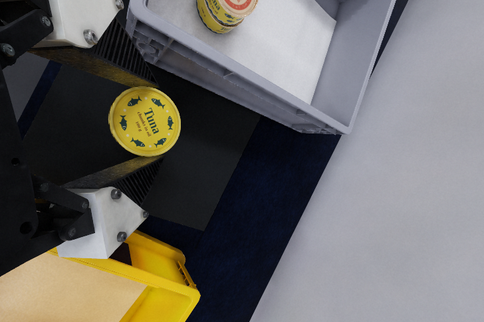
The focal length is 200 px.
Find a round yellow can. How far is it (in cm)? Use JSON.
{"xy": [137, 118], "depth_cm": 20.7}
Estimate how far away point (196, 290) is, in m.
0.293
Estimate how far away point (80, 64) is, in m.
0.129
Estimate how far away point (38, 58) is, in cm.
59.3
